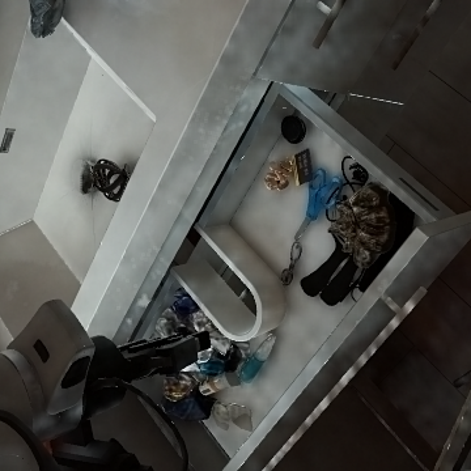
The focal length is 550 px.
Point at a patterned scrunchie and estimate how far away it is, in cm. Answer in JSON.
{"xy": [364, 216], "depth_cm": 77.5}
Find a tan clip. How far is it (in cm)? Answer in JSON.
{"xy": [274, 181], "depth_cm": 88.5}
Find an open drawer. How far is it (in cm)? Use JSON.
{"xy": [281, 402], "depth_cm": 74.1}
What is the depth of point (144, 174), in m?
0.737
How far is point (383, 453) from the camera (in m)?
1.412
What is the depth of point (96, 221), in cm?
102.9
